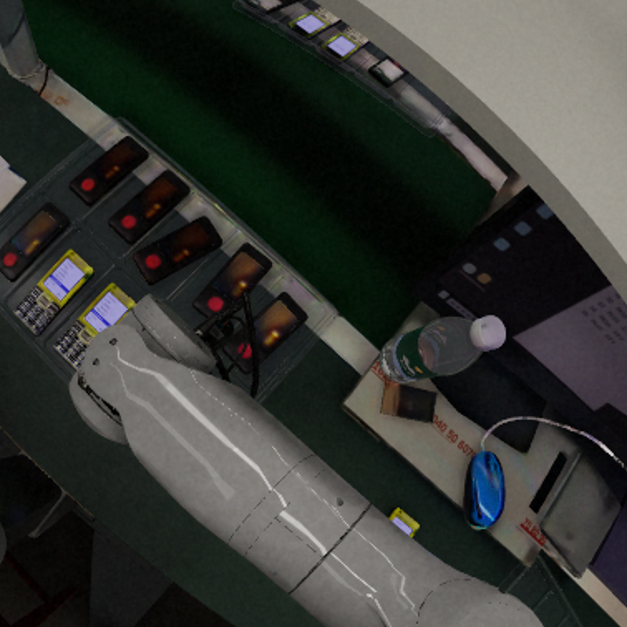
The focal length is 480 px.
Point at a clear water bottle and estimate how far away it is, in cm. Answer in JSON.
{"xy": [435, 344], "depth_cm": 52.7}
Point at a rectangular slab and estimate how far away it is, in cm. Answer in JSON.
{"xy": [277, 329], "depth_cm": 67.8}
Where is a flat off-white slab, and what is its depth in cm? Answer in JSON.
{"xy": [438, 445], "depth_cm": 69.0}
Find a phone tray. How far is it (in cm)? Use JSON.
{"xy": [118, 271], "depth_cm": 65.1}
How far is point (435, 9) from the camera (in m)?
0.199
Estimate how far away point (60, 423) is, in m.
0.609
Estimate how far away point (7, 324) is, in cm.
60.7
